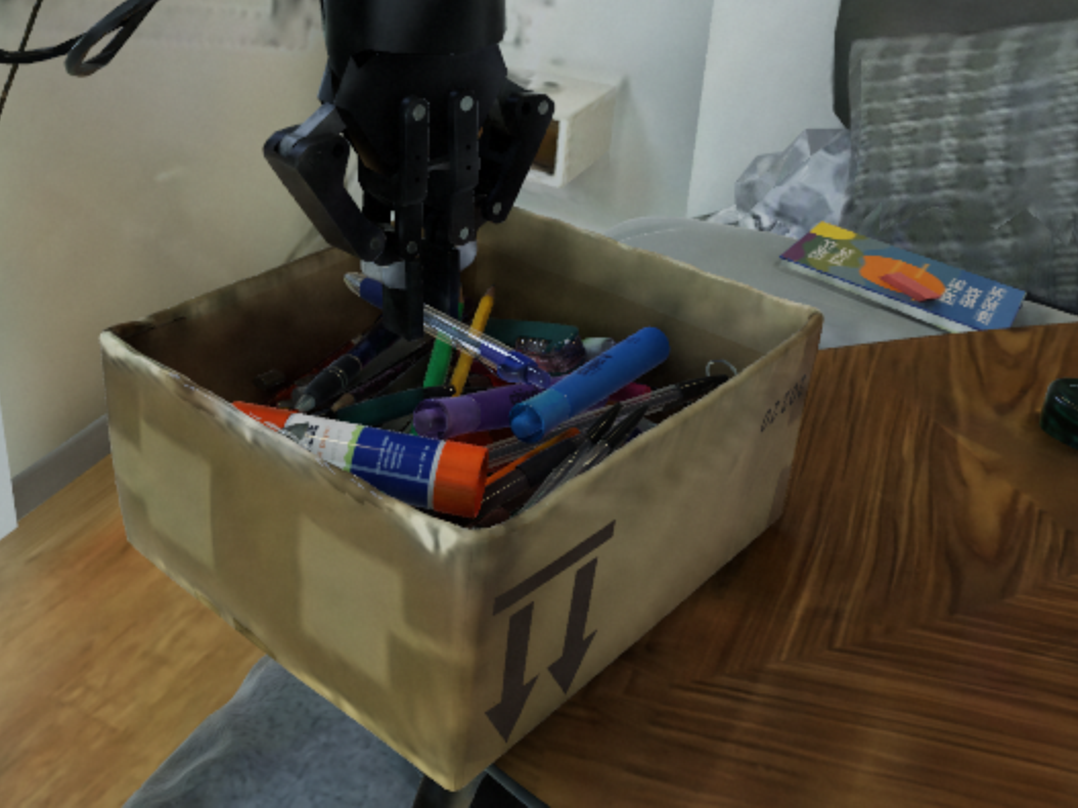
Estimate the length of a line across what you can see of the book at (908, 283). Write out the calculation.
Actual span ≈ 23.9 cm
Edge pixels: (793, 244), (1014, 320)
Span in pixels = √((1014 - 793)² + (320 - 244)²) = 234 px
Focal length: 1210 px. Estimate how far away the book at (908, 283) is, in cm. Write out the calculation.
Distance = focal length × actual span / span in pixels = 1210 × 23.9 / 234 = 123.6 cm
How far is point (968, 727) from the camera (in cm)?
45.6
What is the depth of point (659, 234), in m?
1.382
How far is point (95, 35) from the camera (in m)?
0.428
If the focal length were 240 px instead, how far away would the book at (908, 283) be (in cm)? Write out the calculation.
Distance = focal length × actual span / span in pixels = 240 × 23.9 / 234 = 24.5 cm
